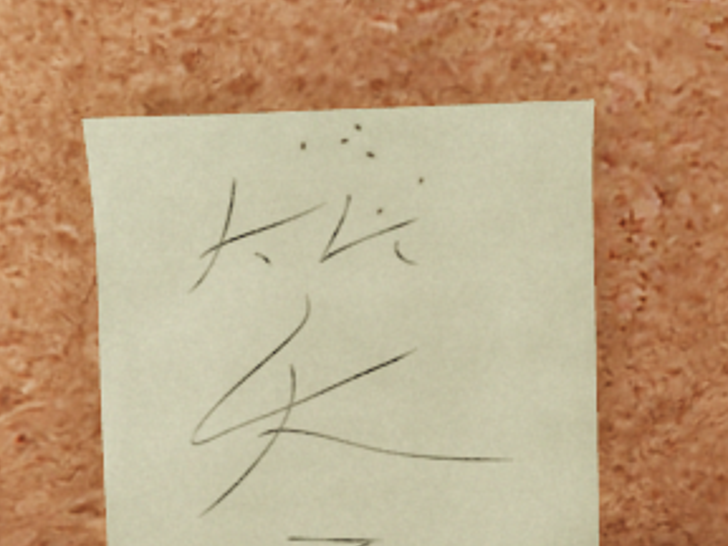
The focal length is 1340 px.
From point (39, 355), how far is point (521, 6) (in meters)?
0.06

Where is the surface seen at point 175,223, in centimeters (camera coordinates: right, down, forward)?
(-1.9, -0.5, 13.7)

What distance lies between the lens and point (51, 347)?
0.14 metres

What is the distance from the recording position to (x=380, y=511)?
140 mm

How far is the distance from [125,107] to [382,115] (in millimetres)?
27

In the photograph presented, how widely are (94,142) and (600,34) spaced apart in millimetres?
52

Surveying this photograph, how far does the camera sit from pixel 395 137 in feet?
0.45

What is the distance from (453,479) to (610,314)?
0.02 metres

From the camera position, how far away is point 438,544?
0.14 metres

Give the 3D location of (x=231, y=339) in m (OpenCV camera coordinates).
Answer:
(-0.014, 0.007, 0.138)

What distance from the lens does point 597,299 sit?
13.8 cm

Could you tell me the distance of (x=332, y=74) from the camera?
0.14 m

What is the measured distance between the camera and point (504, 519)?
140mm

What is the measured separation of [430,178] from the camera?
0.14 metres

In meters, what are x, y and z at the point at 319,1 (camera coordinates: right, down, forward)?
(-0.005, -0.028, 0.135)

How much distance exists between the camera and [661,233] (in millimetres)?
138
